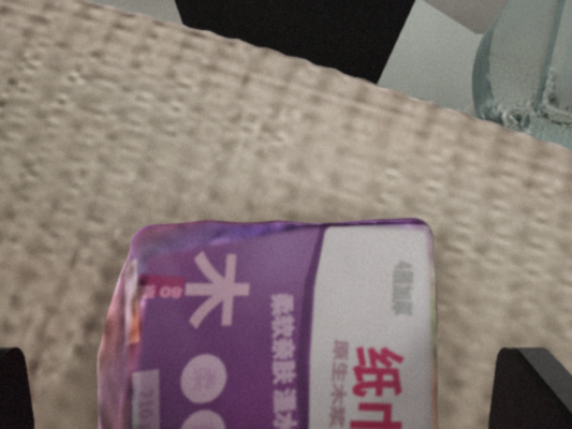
Operator: Between the surface at [12, 424] and the surface at [240, 38], how far is it?
A. 198 millimeters
B. 310 millimeters
C. 487 millimeters
D. 126 millimeters
Robot: B
Operator: Taking the surface at [438, 296] as the closer one, how much farther is the surface at [240, 38]?
A. 120 millimeters
B. 202 millimeters
Robot: B
Operator: depth of the surface at [12, 424]
A. 91 millimeters
B. 45 millimeters
Robot: A
Operator: What distance is the surface at [363, 345] from the camera at?
A. 110 millimeters
B. 27 millimeters
C. 55 millimeters
D. 13 millimeters
Robot: A
Operator: Give an estimate of the distance between the surface at [327, 210] and the surface at [93, 373].
A. 331 millimeters
B. 662 millimeters
C. 166 millimeters
D. 83 millimeters
Robot: D
Operator: From the camera, how far is the surface at [327, 210]?
A. 161 millimeters
B. 301 millimeters
Robot: A
